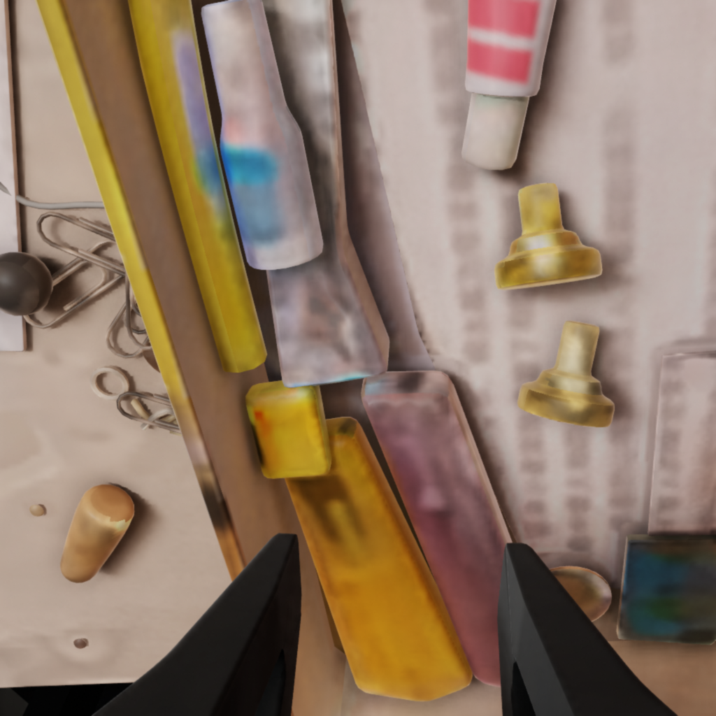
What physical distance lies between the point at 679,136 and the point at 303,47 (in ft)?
0.214

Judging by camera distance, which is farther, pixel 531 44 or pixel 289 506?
pixel 289 506

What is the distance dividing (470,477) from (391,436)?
0.060 feet

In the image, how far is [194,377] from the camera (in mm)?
126

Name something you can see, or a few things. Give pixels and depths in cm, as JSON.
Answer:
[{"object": "shiny gold knob", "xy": [568, 259], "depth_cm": 12.8}, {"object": "long yellow strip", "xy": [152, 19], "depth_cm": 11.0}, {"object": "flat yellow container", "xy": [397, 607], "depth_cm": 17.3}, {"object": "brass-colored knob", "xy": [554, 395], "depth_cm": 14.2}, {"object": "purple rectangular block", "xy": [433, 410], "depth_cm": 14.9}]

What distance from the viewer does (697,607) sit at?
0.597 ft

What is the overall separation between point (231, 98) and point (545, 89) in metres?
0.053

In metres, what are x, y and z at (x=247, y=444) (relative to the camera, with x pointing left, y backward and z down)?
(0.021, -0.149, 0.016)

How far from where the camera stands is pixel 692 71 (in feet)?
0.426

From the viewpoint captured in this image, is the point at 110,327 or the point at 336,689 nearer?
the point at 110,327

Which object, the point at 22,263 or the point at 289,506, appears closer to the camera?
the point at 22,263

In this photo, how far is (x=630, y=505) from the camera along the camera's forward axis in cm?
17.5

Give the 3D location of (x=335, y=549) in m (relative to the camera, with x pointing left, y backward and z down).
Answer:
(0.005, -0.166, 0.040)

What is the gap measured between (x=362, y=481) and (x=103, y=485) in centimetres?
6.5

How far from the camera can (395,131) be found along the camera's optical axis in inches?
5.43

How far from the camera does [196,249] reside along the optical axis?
0.128m

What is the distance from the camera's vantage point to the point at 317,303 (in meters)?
0.140

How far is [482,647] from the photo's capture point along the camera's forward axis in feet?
0.586
